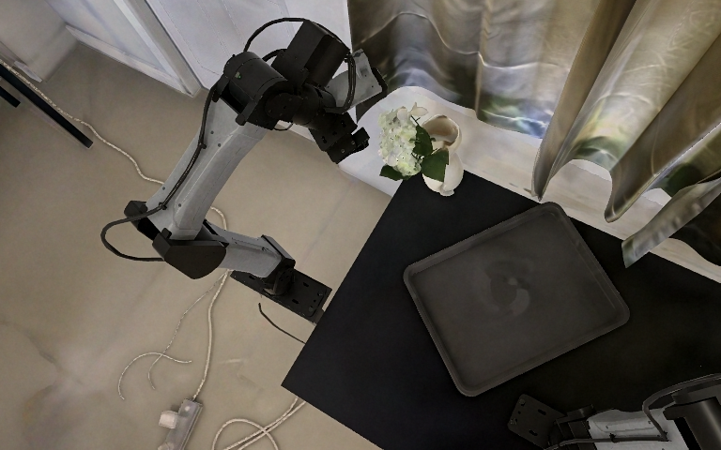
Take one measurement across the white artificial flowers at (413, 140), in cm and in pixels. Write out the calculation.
Real size ≈ 12.1 cm
Opposite edges: (413, 105), (413, 175)
Size in pixels = 175 − 105 = 70 px
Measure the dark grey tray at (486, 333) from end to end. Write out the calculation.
Real size ≈ 36.5 cm
Opposite edges: (431, 336), (595, 257)
Size in pixels = √((595 − 431)² + (336 − 257)²) = 182 px
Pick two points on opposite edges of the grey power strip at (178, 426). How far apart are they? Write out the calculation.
Real size ≈ 11.0 cm
Opposite edges: (160, 418), (191, 432)
Size in pixels = √((191 − 160)² + (432 − 418)²) = 34 px
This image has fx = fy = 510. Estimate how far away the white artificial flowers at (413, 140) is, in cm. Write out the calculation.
Depth = focal length × real size ÷ size in pixels = 510 × 12.1 ÷ 70 = 88.2 cm
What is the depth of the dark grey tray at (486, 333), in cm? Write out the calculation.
Depth = focal length × real size ÷ size in pixels = 510 × 36.5 ÷ 182 = 102.3 cm
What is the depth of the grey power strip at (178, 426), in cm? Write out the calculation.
Depth = focal length × real size ÷ size in pixels = 510 × 11.0 ÷ 34 = 165.0 cm
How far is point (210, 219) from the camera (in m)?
1.983
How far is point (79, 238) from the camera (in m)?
2.019
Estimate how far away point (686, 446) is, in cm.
59.6
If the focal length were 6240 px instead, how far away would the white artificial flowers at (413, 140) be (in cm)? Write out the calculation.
Depth = focal length × real size ÷ size in pixels = 6240 × 12.1 ÷ 70 = 1078.6 cm
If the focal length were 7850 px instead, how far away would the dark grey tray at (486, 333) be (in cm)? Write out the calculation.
Depth = focal length × real size ÷ size in pixels = 7850 × 36.5 ÷ 182 = 1574.3 cm
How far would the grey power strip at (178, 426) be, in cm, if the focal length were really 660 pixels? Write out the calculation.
Depth = focal length × real size ÷ size in pixels = 660 × 11.0 ÷ 34 = 213.5 cm
